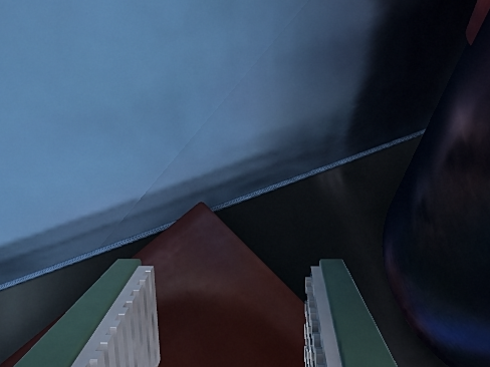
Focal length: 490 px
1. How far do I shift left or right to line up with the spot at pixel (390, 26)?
Close to 36 millimetres right.
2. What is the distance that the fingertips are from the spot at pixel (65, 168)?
I'd put it at 50 millimetres.
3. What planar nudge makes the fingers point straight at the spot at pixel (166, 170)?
The offset is 19 millimetres left and 23 millimetres up.
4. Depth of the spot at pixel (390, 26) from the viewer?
The camera is 113 millimetres from the spot at pixel (390, 26).
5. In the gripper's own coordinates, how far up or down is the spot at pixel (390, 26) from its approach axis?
Nudge it 58 millimetres up.
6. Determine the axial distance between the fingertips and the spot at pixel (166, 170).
It's 34 millimetres.
